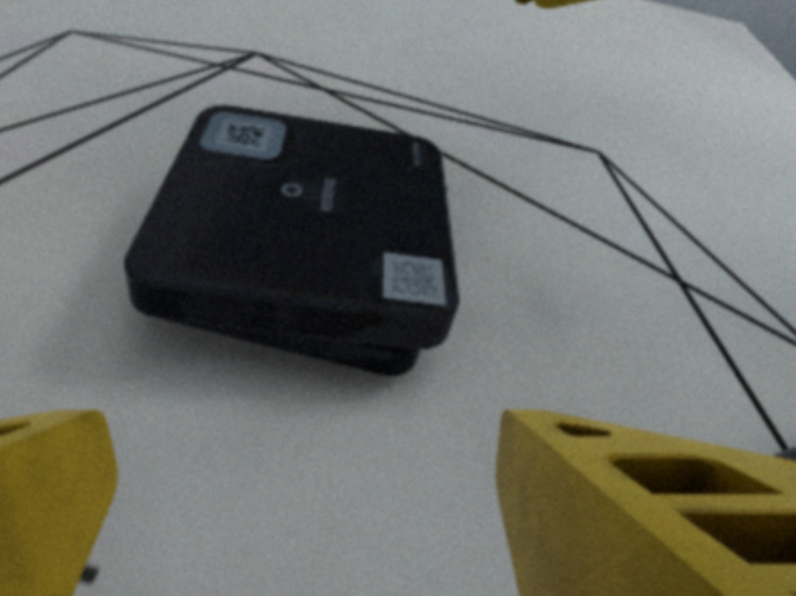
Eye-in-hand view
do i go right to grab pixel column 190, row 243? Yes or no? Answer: no
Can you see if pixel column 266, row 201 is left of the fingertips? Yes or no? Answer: yes
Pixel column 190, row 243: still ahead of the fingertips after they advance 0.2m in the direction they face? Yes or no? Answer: no
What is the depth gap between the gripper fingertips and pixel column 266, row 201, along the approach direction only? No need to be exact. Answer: 0.13m
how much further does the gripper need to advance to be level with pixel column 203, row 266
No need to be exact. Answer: 0.09m
